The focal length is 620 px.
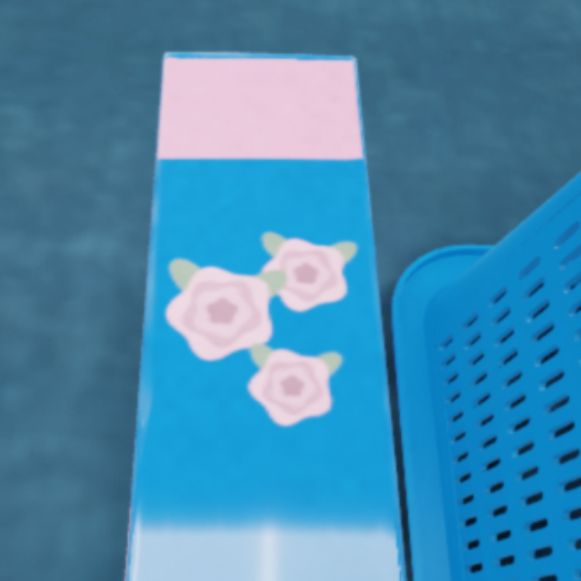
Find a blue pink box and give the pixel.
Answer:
(246, 529)

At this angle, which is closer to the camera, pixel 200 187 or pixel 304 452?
pixel 304 452

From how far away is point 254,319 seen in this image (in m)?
0.137

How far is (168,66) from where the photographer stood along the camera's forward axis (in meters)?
0.178

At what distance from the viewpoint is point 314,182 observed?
0.524 ft

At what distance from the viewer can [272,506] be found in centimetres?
11.5

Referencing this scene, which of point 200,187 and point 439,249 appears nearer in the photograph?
point 200,187

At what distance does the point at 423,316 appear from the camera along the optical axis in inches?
10.32

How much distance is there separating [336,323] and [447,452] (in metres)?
0.110

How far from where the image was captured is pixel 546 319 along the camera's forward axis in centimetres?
18.7

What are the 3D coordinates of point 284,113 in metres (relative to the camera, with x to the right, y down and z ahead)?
(-0.003, -0.045, 0.171)

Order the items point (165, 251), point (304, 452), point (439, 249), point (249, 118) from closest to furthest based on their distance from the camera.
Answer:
1. point (304, 452)
2. point (165, 251)
3. point (249, 118)
4. point (439, 249)

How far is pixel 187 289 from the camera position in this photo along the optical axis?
14.0cm

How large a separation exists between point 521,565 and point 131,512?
12.0 centimetres

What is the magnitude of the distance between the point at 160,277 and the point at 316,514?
0.207 feet

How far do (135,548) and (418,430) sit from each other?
14.7cm

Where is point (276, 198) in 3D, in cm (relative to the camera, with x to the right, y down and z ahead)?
(-0.4, -2.1, 15.6)

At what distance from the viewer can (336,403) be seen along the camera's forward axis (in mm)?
128
